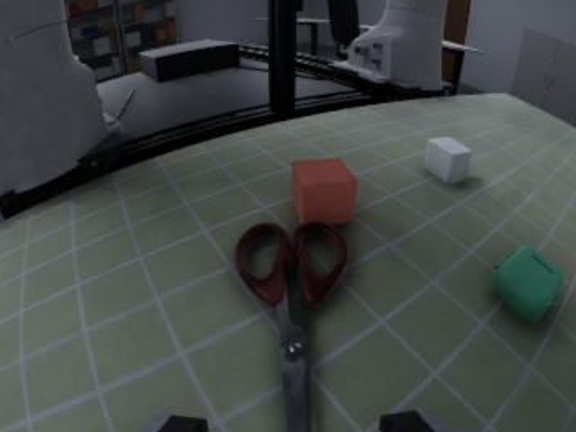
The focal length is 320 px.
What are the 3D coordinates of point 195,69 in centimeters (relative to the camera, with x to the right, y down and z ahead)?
(-23.7, -38.2, 73.9)

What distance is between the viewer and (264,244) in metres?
0.198

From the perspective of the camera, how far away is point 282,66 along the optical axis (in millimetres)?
430

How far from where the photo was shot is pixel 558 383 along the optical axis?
0.108m

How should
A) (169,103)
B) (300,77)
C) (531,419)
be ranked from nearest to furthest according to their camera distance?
(531,419)
(169,103)
(300,77)

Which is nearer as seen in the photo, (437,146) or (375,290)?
(375,290)

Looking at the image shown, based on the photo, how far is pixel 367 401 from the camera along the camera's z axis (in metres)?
0.117

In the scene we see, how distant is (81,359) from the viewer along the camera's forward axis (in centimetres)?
12.8

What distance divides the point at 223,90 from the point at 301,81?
0.174m

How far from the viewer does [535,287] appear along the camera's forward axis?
0.140 meters

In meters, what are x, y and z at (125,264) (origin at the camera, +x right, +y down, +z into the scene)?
(-0.105, 0.029, 0.183)

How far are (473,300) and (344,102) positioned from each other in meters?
0.473

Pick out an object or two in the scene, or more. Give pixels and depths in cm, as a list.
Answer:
- orange block [323, 182]: 19.2 cm
- green earphone case [539, 279]: 14.5 cm
- white block [441, 159]: 25.8 cm
- red handled scissors [321, 288]: 15.8 cm

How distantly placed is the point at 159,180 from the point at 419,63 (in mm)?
465

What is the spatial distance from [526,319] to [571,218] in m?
0.185

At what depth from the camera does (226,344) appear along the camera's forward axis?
141mm

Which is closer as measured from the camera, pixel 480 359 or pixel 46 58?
pixel 480 359

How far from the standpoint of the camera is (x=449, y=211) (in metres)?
0.229
